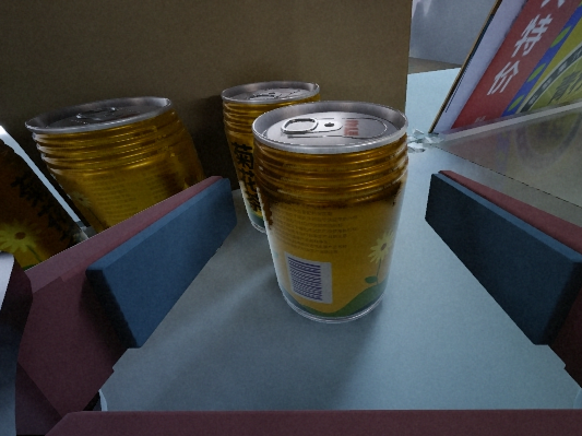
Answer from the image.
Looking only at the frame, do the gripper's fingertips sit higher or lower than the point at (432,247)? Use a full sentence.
The gripper's fingertips are higher in the frame.
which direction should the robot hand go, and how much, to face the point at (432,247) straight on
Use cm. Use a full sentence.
The lateral and vertical move bringing the gripper in line with the point at (432,247) is 7.0 centimeters to the right and 5.2 centimeters down.
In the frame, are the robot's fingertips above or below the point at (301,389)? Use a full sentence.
In the frame, the robot's fingertips are above the point at (301,389).
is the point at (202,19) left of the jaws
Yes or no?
yes
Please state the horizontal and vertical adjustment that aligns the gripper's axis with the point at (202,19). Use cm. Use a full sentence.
The sideways and vertical offset from the gripper's axis to the point at (202,19) is 8.2 centimeters to the left and 8.6 centimeters up.
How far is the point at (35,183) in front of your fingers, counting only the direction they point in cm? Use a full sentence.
Depth-wise, along the approach, the point at (35,183) lies in front of the fingers by 1.4 centimeters.
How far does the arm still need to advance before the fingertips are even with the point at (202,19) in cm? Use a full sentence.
The forward offset of the point at (202,19) from the gripper's fingertips along the gripper's axis is 9.2 centimeters.
